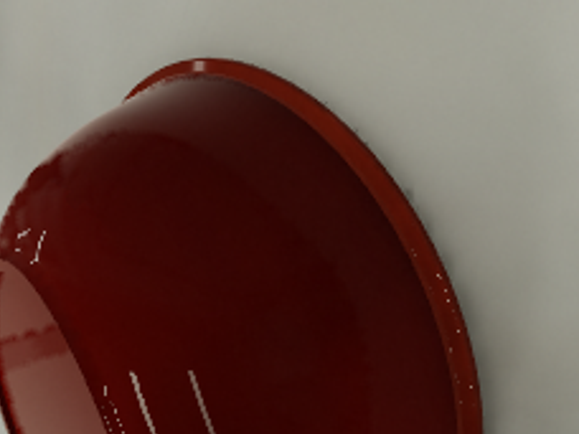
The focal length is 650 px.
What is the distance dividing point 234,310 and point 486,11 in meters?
0.065

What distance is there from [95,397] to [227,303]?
0.030 meters

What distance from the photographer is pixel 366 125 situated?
12.5cm

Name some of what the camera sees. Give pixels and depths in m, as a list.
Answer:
- red bowl (163, 257): 0.113 m

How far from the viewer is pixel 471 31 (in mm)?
104

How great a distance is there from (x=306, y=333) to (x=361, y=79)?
49 mm

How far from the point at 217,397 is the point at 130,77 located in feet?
0.371

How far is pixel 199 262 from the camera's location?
0.367 ft

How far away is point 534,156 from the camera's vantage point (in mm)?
101

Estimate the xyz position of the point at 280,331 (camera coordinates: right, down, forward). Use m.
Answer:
(-0.001, 0.019, 0.109)

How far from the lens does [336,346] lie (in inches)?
4.34

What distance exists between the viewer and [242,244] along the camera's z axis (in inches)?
4.46

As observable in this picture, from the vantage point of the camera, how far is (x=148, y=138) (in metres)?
0.130

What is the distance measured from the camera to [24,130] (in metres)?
0.261

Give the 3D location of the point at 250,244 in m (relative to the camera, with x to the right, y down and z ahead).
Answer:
(-0.007, 0.005, 0.113)
